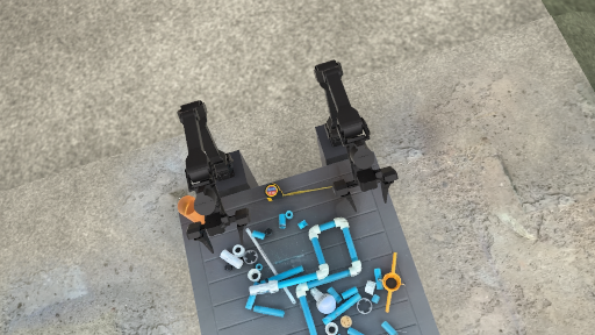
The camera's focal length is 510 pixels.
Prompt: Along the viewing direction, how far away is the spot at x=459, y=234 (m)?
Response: 2.40 meters

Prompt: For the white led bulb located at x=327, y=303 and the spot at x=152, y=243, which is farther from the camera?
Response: The spot at x=152, y=243

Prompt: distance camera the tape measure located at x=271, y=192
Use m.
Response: 1.81 meters

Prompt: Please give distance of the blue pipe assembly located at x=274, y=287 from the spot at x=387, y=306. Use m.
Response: 0.37 meters

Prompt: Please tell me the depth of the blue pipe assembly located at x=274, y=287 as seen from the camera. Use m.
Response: 1.66 meters

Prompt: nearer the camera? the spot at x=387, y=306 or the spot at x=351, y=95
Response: The spot at x=387, y=306

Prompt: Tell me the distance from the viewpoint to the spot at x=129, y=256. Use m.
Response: 2.61 meters

